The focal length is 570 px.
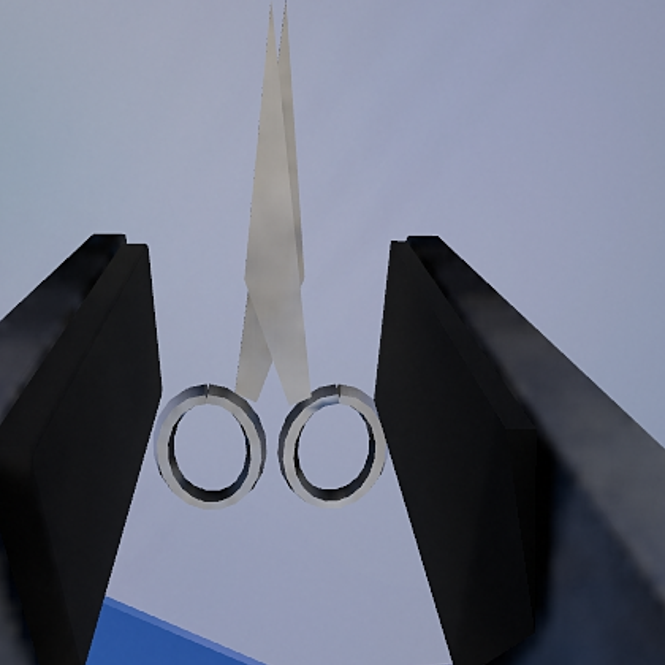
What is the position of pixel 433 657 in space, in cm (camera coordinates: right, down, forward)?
(2.5, 8.3, 14.8)

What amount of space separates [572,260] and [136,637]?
0.126 meters

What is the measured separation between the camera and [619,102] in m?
0.089

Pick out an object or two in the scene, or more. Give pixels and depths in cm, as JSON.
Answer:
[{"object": "silver scissors", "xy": [273, 163], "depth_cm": 8.4}]

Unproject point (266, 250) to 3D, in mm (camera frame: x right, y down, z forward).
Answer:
(-11, -13, 90)

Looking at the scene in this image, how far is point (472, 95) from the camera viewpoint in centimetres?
8.6

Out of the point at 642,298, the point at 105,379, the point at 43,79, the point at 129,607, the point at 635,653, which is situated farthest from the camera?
the point at 129,607

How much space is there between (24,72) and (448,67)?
0.061 metres

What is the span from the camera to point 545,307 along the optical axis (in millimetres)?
104

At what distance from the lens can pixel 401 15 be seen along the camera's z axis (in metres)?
0.080

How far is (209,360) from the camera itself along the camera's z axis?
10.2 cm

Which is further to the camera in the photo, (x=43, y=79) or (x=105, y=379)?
(x=43, y=79)

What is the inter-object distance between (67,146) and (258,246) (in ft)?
0.106

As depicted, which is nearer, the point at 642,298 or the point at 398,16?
the point at 398,16

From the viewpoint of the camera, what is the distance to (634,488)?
1.34 inches

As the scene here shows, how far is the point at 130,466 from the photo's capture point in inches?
2.36

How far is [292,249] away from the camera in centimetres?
9.0
